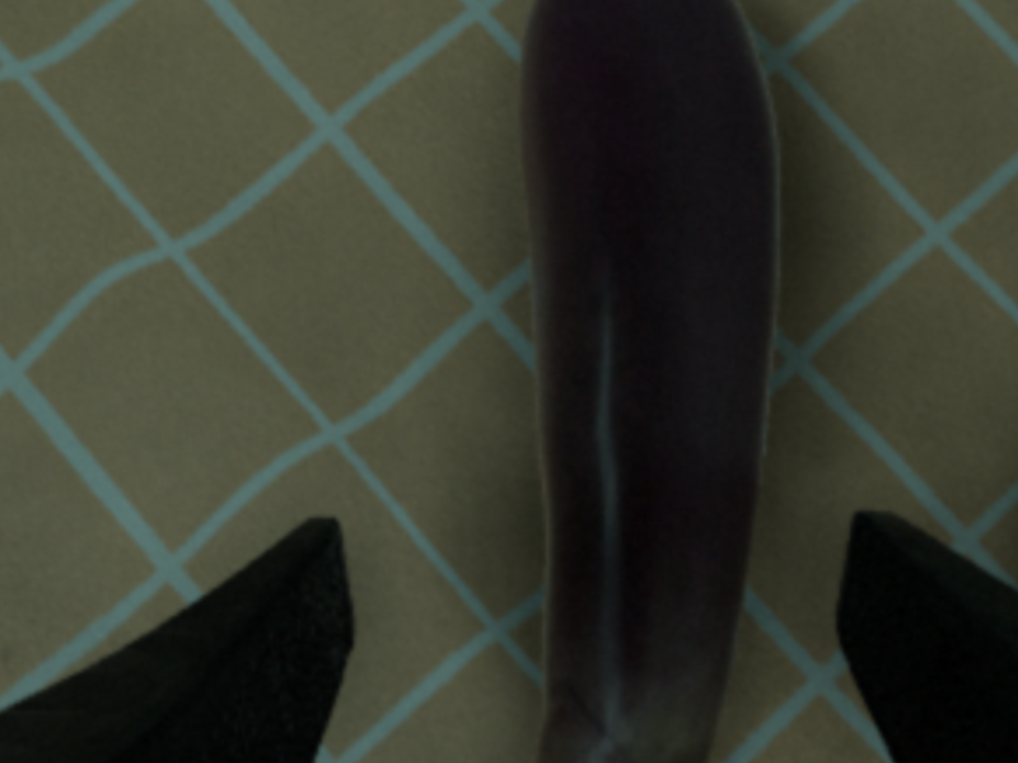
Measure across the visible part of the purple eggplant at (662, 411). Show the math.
Real span: about 3.6 cm
Edges: (535, 414), (769, 410)
Apparent span = sqrt((769 - 535)^2 + (414 - 410)^2) = 234 px
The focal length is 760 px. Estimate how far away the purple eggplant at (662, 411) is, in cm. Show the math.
Distance = focal length * real span / apparent span = 760 * 3.6 / 234 = 11.7 cm
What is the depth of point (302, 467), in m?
0.14
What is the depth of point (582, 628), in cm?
11.4
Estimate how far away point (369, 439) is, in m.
0.15
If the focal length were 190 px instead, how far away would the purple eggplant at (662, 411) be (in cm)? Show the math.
Distance = focal length * real span / apparent span = 190 * 3.6 / 234 = 2.9 cm
